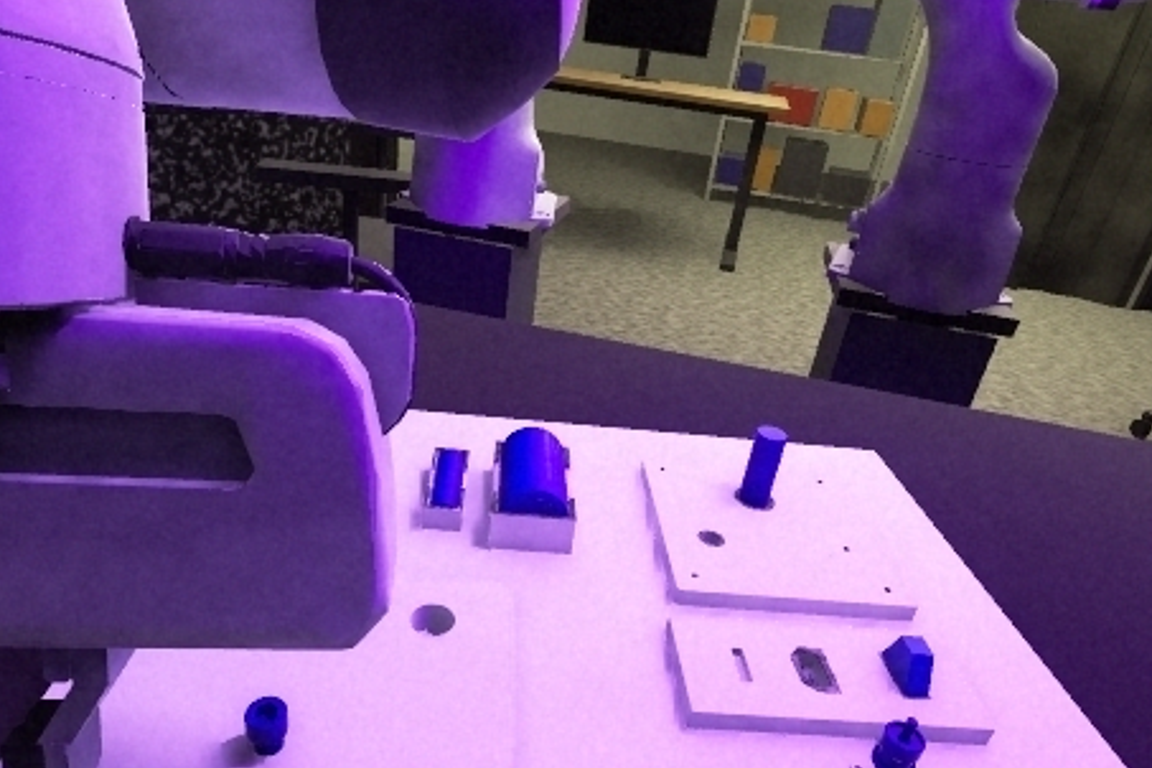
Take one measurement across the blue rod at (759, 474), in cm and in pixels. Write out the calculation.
True size ≈ 4.3 cm
Opposite edges: (751, 505), (773, 427)
Size in the image = √((773 - 751)² + (505 - 427)²) = 81 px
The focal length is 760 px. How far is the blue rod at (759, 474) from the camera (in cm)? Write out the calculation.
Distance from the camera = focal length · true size / size in the image = 760 · 4.3 / 81 = 40.3 cm
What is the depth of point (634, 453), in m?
0.45
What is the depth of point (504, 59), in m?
0.20
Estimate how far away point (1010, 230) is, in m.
0.74
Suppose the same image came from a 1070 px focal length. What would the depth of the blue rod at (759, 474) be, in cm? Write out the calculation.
Distance from the camera = focal length · true size / size in the image = 1070 · 4.3 / 81 = 56.8 cm
